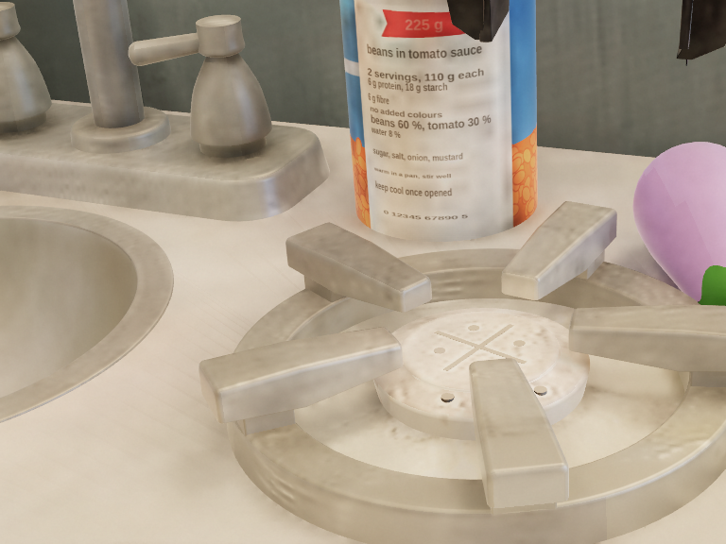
the spot at x=124, y=93 camera distance - 46.8 cm.
estimated 3D distance, the spot at x=706, y=174 to the tap handle at x=230, y=130 - 17.0 cm.
the spot at x=378, y=172 behind the spot at x=706, y=174 (depth) - 5.6 cm.
lens-to-spot at x=499, y=90 distance - 39.7 cm.
farthest of the spot at x=446, y=365 and the tap handle at x=230, y=130 - The tap handle at x=230, y=130.
distance from the spot at x=365, y=105 to the spot at x=604, y=381 - 12.9 cm.
z offset the spot at x=365, y=105 from the spot at x=604, y=381 - 8.1 cm.
